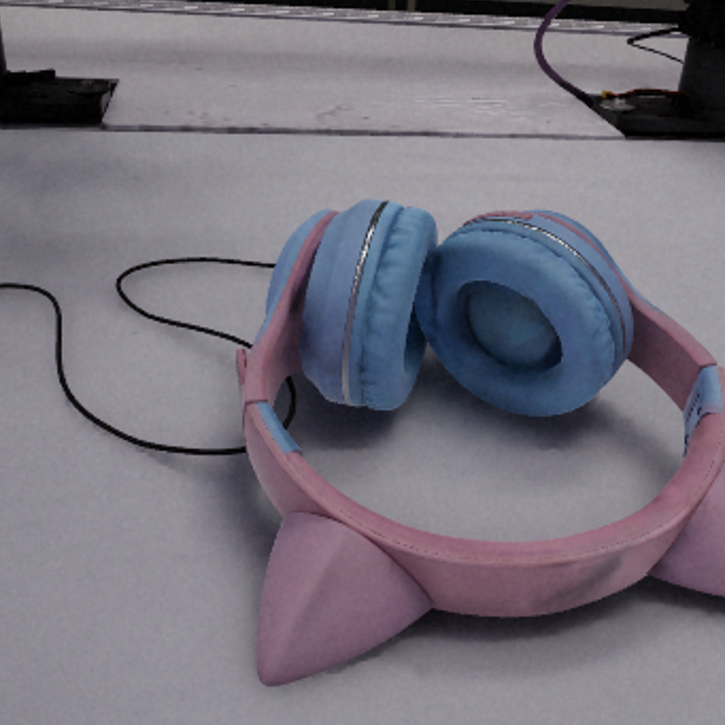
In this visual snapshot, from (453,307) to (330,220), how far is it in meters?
0.063

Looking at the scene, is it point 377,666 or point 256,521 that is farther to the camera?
point 256,521

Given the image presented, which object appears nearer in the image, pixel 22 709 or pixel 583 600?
pixel 22 709

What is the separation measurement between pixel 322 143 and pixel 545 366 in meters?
0.353

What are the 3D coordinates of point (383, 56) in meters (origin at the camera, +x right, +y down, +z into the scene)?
(0.022, -0.320, 0.877)

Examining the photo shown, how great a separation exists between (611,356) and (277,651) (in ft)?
0.516

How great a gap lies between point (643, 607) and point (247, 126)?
1.604ft

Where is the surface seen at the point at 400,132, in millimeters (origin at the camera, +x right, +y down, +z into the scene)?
(30, -180, 662)

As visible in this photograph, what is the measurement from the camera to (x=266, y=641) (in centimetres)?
24.6

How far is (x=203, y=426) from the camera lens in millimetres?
339

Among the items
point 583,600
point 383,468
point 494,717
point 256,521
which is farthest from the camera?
point 383,468

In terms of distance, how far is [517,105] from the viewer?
0.747 metres

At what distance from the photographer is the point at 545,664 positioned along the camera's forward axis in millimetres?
250

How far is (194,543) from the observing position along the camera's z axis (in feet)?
0.941

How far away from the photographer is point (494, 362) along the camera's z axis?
353 mm

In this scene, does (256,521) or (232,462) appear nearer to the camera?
(256,521)

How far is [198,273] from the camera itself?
44.7 centimetres

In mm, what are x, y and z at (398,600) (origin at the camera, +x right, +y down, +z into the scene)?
(11, 68, 250)

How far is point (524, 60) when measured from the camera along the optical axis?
2.967 feet

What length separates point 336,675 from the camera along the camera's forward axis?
246 mm

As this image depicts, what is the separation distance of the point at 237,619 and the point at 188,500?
5.6cm

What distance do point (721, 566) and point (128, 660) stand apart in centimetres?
17.6

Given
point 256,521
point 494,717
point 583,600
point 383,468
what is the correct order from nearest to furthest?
point 494,717 → point 583,600 → point 256,521 → point 383,468
